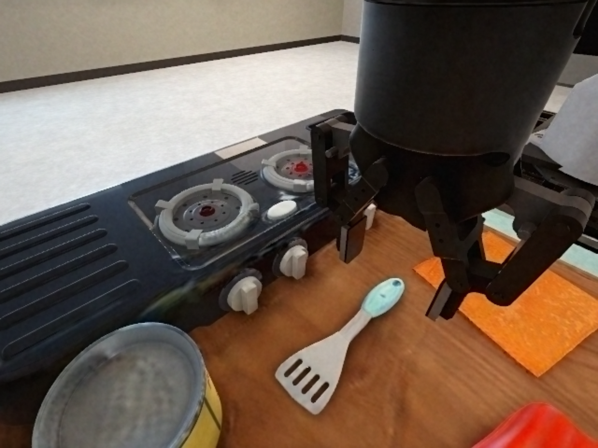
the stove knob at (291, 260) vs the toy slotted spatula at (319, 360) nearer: The toy slotted spatula
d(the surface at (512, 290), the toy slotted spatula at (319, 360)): 0.117 m
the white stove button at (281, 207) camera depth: 0.257 m
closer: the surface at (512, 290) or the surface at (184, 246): The surface at (512, 290)
